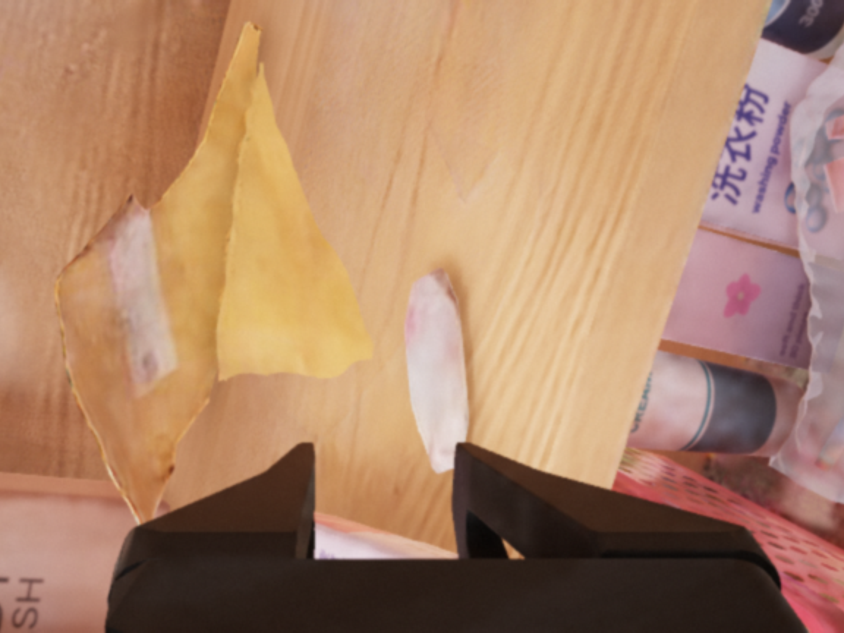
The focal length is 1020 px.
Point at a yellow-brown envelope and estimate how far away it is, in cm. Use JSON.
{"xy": [224, 226], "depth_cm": 39.9}
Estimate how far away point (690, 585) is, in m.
0.104
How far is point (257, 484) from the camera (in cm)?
14.1
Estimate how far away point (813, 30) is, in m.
0.480
